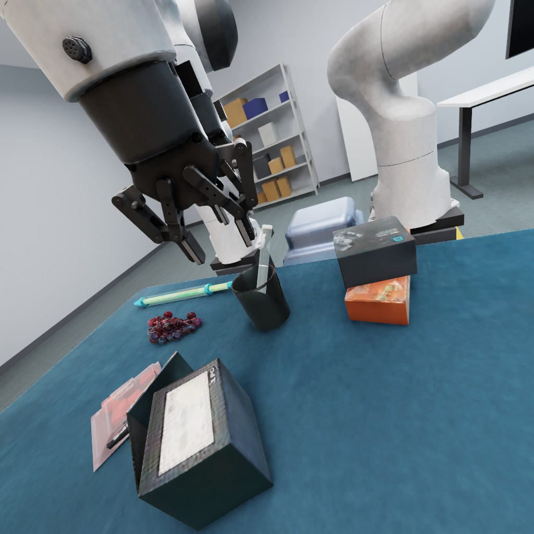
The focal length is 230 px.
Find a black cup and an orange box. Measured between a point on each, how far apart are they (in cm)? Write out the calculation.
Black cup: pixel (265, 306), depth: about 40.1 cm
Orange box: pixel (382, 299), depth: about 33.0 cm
Difference in the image plane: about 17.1 cm
Depth difference = 40.1 - 33.0 = 7.1 cm
Straight-line distance = sqrt(difference in the image plane^2 + depth difference^2) = sqrt(17.1^2 + 7.1^2) = 18.5 cm
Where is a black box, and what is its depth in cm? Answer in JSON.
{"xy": [178, 459], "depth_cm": 19.8}
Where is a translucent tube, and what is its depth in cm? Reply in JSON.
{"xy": [265, 244], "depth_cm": 42.1}
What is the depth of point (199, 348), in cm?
46.1
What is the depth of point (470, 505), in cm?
18.1
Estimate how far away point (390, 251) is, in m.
0.33
